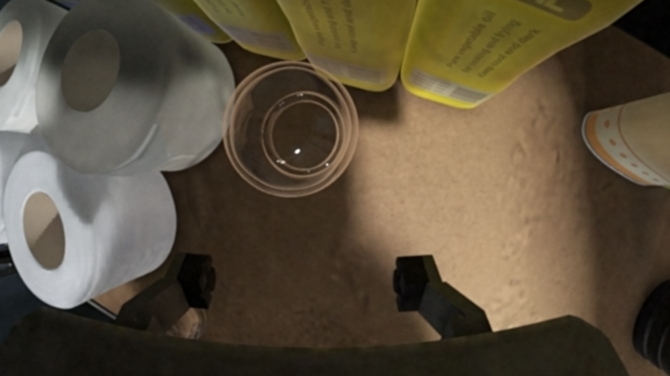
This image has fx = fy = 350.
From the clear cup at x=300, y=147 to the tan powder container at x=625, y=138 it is 20.1 centimeters.
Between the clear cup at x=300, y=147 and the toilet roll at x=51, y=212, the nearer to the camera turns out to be the clear cup.
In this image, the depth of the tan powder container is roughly 15.7 centimeters.
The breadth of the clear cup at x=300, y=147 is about 6.8 centimeters.
